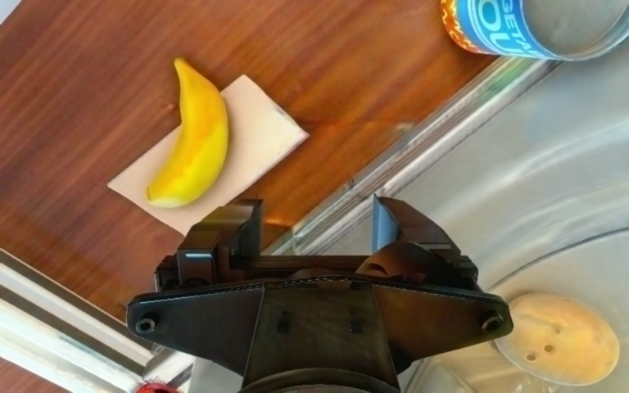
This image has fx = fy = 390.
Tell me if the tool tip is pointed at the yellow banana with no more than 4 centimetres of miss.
no

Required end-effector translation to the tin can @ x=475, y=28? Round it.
right: 8 centimetres, up: 8 centimetres and forward: 7 centimetres

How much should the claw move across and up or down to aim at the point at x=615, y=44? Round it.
right: 13 centimetres and up: 7 centimetres

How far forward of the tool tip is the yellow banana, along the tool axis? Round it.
6 centimetres

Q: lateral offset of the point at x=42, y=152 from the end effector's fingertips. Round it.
left: 17 centimetres

